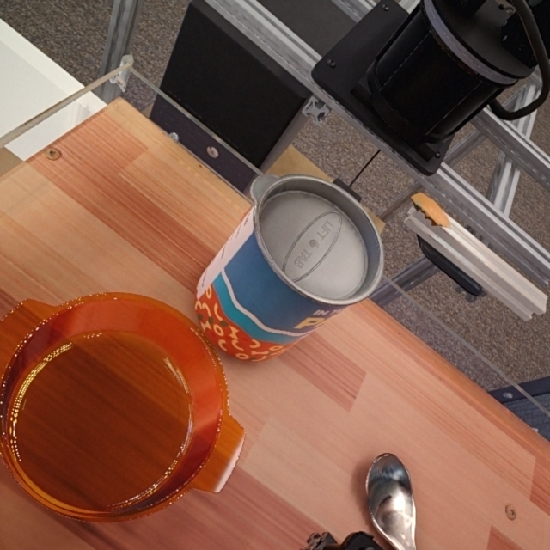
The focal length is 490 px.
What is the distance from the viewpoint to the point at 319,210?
0.23 metres

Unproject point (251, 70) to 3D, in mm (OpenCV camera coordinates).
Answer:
(-26, -222, 532)

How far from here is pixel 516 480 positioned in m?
0.31

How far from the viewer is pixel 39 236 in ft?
0.78

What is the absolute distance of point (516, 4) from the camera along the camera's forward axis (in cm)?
29.6

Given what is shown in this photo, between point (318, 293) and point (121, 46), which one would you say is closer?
point (318, 293)

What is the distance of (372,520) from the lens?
24.7 centimetres

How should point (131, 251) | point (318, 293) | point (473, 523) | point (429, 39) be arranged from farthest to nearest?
point (429, 39)
point (473, 523)
point (131, 251)
point (318, 293)

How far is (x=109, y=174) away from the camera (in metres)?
0.27

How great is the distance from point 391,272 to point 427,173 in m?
0.73

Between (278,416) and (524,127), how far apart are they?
1.714 ft

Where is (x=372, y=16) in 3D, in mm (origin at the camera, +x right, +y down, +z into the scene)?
(95, -250, 476)

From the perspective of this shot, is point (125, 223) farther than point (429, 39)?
No

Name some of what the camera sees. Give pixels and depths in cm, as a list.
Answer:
- spoon [389,521]: 25.2 cm
- orange clear bowl [146,412]: 22.2 cm

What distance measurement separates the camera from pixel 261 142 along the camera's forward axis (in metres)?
0.59

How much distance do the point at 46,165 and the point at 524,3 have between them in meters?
0.29

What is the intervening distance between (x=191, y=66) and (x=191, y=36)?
0.04 metres

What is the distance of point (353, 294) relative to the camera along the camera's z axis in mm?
213
